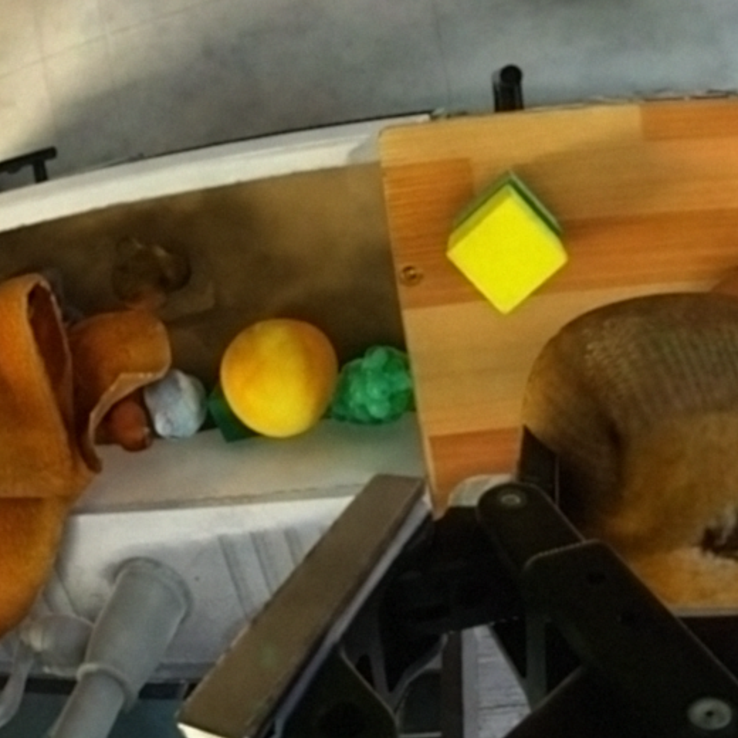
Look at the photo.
Depth comparison between the round yellow toy at (x=278, y=365) and the yellow block at (x=505, y=223): which is farther? the round yellow toy
Depth comparison between the surface at (x=324, y=192) and the surface at (x=268, y=718): which is farther? the surface at (x=324, y=192)
Depth comparison between the surface at (x=427, y=371) and the surface at (x=9, y=144): which is farther? the surface at (x=9, y=144)
Depth comparison between the surface at (x=645, y=664) and the surface at (x=95, y=681): which is farther? the surface at (x=95, y=681)
What distance is the surface at (x=691, y=205) from the camera at? ~28.4 cm
need distance the surface at (x=427, y=371) to the surface at (x=9, y=144) ~82.6 cm
The yellow block at (x=505, y=223) to the round yellow toy at (x=278, y=365), how far? ~16.9 cm
